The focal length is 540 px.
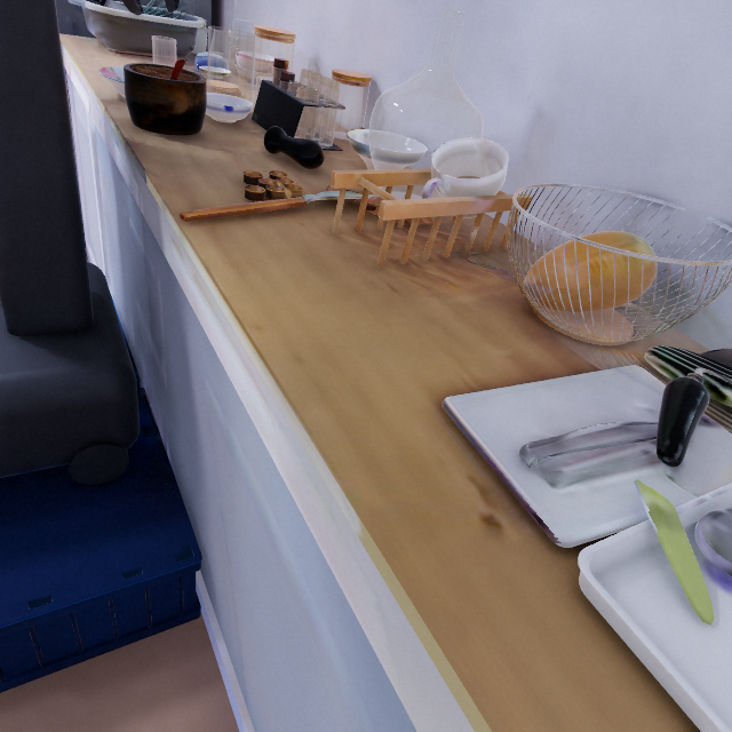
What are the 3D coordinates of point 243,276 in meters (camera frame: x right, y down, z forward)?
(-0.133, -0.097, 0.582)

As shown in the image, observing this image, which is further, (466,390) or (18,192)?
(18,192)

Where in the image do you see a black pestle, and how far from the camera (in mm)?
(311, 157), 918 mm

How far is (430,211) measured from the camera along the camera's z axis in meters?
0.648

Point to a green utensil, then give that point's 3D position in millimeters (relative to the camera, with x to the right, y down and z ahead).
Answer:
(694,583), at (202, 134, 330)

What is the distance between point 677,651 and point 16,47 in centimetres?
96.3

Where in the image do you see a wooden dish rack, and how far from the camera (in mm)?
[460,205], 673 mm

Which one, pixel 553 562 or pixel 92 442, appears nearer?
pixel 553 562

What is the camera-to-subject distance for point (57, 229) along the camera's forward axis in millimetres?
869

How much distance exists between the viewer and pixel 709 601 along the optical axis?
32.7 cm

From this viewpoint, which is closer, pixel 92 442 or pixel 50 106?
pixel 50 106

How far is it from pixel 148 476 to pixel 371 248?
2.170ft

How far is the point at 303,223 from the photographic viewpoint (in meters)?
0.738

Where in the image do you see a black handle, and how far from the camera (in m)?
[678, 398], 0.451 m

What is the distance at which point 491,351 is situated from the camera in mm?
545

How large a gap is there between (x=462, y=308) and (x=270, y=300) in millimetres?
218

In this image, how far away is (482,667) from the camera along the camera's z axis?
0.279 metres

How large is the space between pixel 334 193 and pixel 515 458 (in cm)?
57.3

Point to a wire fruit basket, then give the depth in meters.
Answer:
(596, 323), 0.630 meters

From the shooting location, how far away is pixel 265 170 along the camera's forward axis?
0.900m

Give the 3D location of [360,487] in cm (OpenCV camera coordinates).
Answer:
(-0.4, 8.3, 36.5)

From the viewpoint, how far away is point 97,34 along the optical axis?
1515 mm
